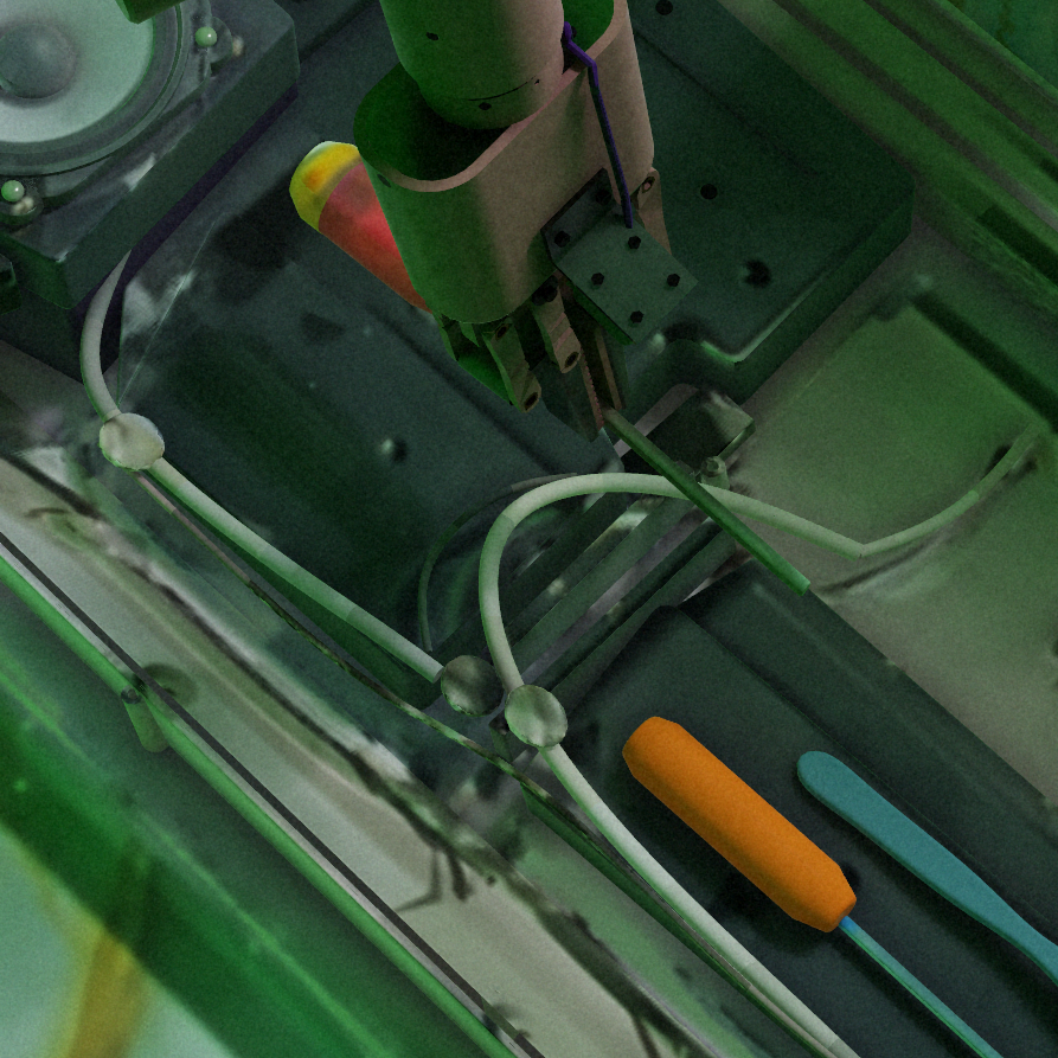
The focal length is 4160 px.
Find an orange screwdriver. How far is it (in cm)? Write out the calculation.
Pixel: (809, 885)
Opposite edges: (808, 924), (846, 880)
Apparent size = √((846 - 808)² + (924 - 880)²) = 58 px
True size ≈ 1.9 cm
Distance from the camera = focal length × true size / apparent size = 4160 × 1.9 / 58 = 136.3 cm
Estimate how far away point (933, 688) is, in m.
1.433
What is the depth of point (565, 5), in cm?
118.3
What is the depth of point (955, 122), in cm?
147.8
